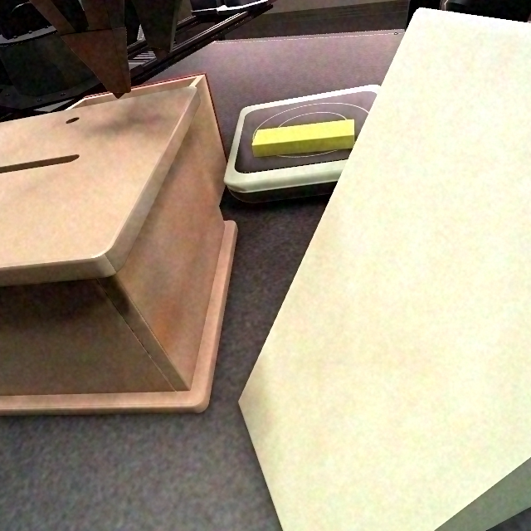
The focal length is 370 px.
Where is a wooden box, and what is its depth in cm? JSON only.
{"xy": [58, 258], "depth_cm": 11.6}
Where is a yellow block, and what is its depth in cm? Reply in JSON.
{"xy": [341, 132], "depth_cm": 27.7}
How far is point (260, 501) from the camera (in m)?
0.155
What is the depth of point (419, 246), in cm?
9.2
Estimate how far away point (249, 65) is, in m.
0.601
